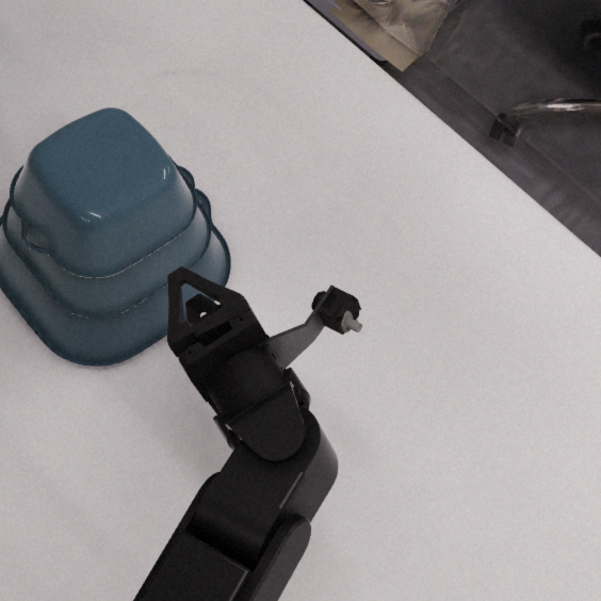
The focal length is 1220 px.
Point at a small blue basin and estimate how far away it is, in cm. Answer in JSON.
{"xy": [71, 192], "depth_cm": 107.0}
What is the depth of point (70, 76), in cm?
136.2
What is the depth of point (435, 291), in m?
1.256
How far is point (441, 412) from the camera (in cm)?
118.3
